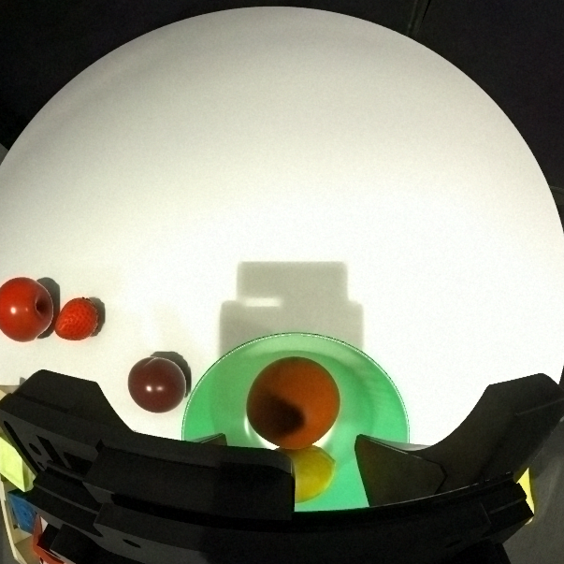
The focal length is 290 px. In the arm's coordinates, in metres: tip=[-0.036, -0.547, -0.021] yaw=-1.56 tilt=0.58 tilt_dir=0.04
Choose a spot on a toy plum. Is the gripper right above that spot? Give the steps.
Toy plum: at (163, 377)
Where the gripper would land: (291, 426)
Offset right in the image ≈ -0.106 m
Offset up in the image ≈ 0.025 m
Image right, in the arm's axes = (cos(yaw), sin(yaw)) = (cos(-1.56), sin(-1.56)) = (0.011, -1.000)
Image up, in the arm's axes = (-sin(yaw), cos(yaw)) = (1.000, 0.011)
Move = offset right * image right + offset up * image up = -0.106 * (0.011, -1.000) + 0.025 * (1.000, 0.011) = (0.024, 0.106) m
New position = tip + move = (-0.036, -0.547) + (0.024, 0.106) = (-0.012, -0.441) m
Distance to move = sqrt(0.024^2 + 0.106^2) = 0.109 m
Lined up (within 0.02 m)? 0.109 >= 0.02, so no
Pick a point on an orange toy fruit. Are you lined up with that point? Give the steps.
Orange toy fruit: at (297, 399)
Where the gripper would land: (291, 426)
Offset right in the image ≈ 0.003 m
Offset up in the image ≈ 0.018 m
Image right, in the arm's axes = (cos(yaw), sin(yaw)) = (cos(-1.56), sin(-1.56)) = (0.011, -1.000)
Image up, in the arm's axes = (-sin(yaw), cos(yaw)) = (1.000, 0.011)
Move = offset right * image right + offset up * image up = 0.003 * (0.011, -1.000) + 0.018 * (1.000, 0.011) = (0.018, -0.003) m
New position = tip + move = (-0.036, -0.547) + (0.018, -0.003) = (-0.018, -0.550) m
Distance to move = sqrt(0.018^2 + (-0.003)^2) = 0.018 m
Lined up (within 0.02 m)? 0.018 < 0.02, so yes
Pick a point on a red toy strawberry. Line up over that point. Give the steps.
Red toy strawberry: at (75, 318)
Where the gripper would land: (291, 426)
Offset right in the image ≈ -0.210 m
Offset up in the image ≈ 0.067 m
Image right, in the arm's axes = (cos(yaw), sin(yaw)) = (cos(-1.56), sin(-1.56)) = (0.011, -1.000)
Image up, in the arm's axes = (-sin(yaw), cos(yaw)) = (1.000, 0.011)
Move = offset right * image right + offset up * image up = -0.210 * (0.011, -1.000) + 0.067 * (1.000, 0.011) = (0.065, 0.211) m
New position = tip + move = (-0.036, -0.547) + (0.065, 0.211) = (0.029, -0.336) m
Distance to move = sqrt(0.065^2 + 0.211^2) = 0.221 m
Lined up before the move (within 0.02 m)? 0.221 >= 0.02, so no
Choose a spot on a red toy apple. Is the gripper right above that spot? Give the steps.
Red toy apple: at (21, 314)
Where the gripper would land: (291, 426)
Offset right in the image ≈ -0.281 m
Offset up in the image ≈ 0.063 m
Image right, in the arm's axes = (cos(yaw), sin(yaw)) = (cos(-1.56), sin(-1.56)) = (0.011, -1.000)
Image up, in the arm's axes = (-sin(yaw), cos(yaw)) = (1.000, 0.011)
Move = offset right * image right + offset up * image up = -0.281 * (0.011, -1.000) + 0.063 * (1.000, 0.011) = (0.060, 0.282) m
New position = tip + move = (-0.036, -0.547) + (0.060, 0.282) = (0.024, -0.265) m
Distance to move = sqrt(0.060^2 + 0.282^2) = 0.288 m
Lined up (within 0.02 m)? 0.288 >= 0.02, so no
